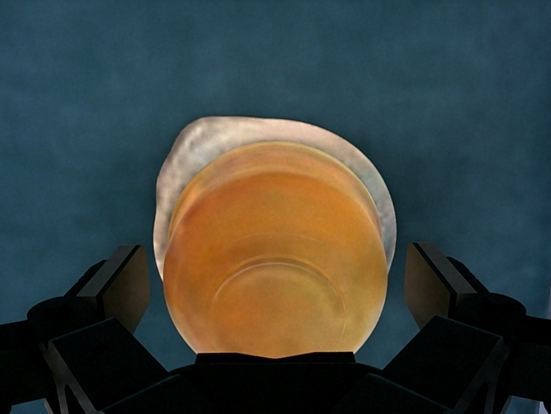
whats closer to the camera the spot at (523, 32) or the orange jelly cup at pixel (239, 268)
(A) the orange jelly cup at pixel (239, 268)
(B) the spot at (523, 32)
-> A
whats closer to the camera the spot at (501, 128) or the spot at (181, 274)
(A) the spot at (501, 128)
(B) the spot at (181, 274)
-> B
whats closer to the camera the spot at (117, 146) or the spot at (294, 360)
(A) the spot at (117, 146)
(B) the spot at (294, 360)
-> B
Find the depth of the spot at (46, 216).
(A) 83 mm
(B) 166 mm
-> B
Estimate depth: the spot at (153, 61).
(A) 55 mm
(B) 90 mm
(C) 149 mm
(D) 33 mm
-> C
